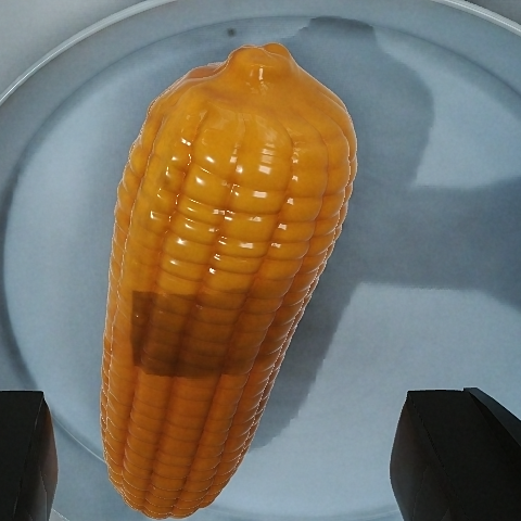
From where the fingers are now, what move reaches pixel 50,217? Give all three directions. Reply in plain English.
Roughly 4 centimetres left, 1 centimetre up and 7 centimetres forward.

Is pixel 314,329 found on the right side of the jaws from the camera's view? Reply YES or NO.
YES

to point at pixel 113,43 how must the gripper move in left right and up down
Reply in plain English.
The offset is 2 centimetres left and 6 centimetres up.

How close are the fingertips to the orange corn at 188,379, distance-wise? Reply in plain English.
3 centimetres in a straight line.

